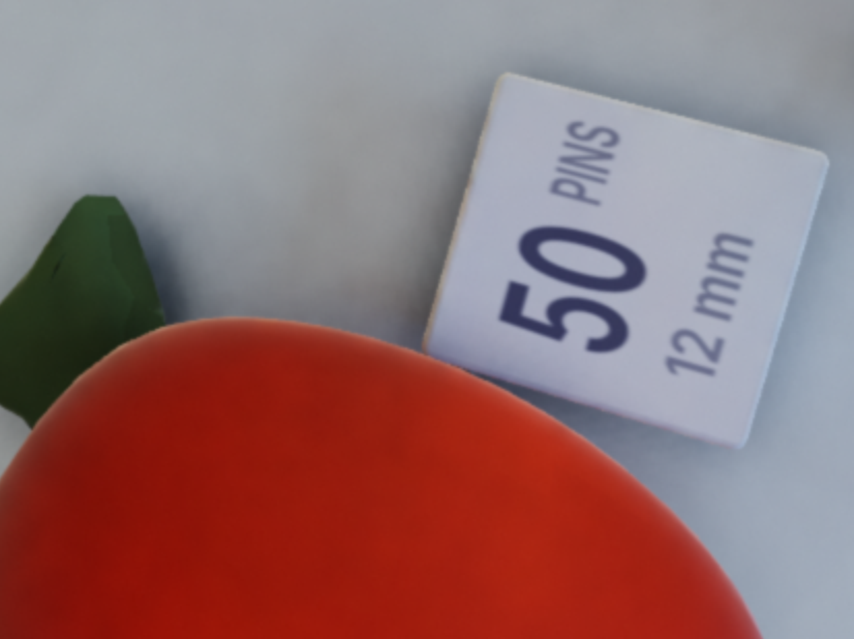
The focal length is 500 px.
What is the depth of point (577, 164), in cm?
7.4
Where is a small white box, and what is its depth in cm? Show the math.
Location: (668, 327)
Endpoints: (461, 210), (787, 303)
Span in the image = √((787 − 461)² + (303 − 210)²) = 339 px
Physical span ≈ 4.9 cm
Depth = focal length × physical span / span in the image = 500 × 4.9 / 339 = 7.2 cm
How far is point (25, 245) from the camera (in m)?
0.110
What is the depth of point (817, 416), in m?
0.097
